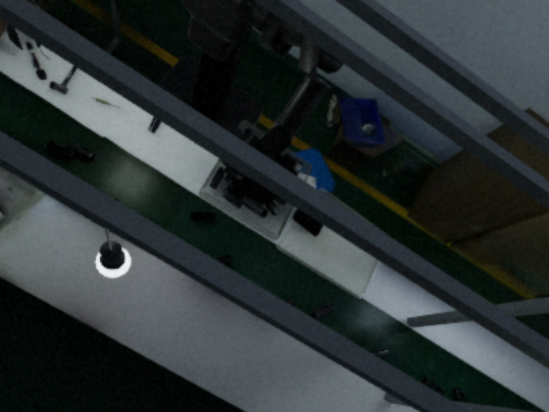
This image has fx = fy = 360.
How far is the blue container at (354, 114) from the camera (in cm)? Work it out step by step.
Actual span ≈ 35.1 cm
Edge pixels: (352, 97), (363, 147)
Apparent span = sqrt((363 - 352)^2 + (147 - 97)^2) = 51 px
Distance from the camera = focal length * actual span / apparent span = 360 * 35.1 / 51 = 247.8 cm
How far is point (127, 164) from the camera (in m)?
1.411
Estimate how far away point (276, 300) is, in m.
0.483
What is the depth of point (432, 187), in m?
2.717
